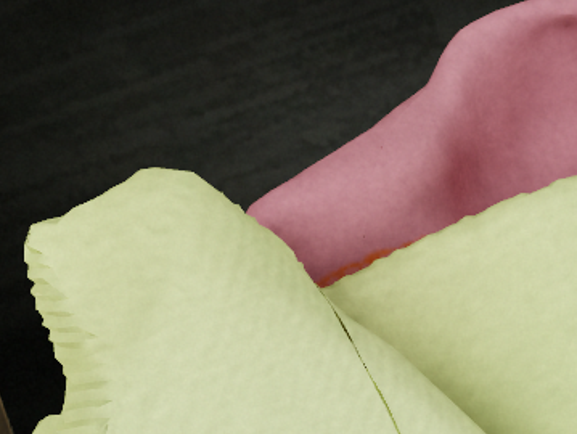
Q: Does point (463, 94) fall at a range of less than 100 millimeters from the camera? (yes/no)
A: no
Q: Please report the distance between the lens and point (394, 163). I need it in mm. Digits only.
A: 201
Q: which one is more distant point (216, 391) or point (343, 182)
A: point (343, 182)
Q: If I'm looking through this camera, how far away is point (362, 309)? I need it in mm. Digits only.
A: 185
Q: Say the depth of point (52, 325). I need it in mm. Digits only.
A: 173
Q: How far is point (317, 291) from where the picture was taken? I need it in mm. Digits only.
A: 163
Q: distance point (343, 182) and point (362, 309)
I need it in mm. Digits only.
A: 22
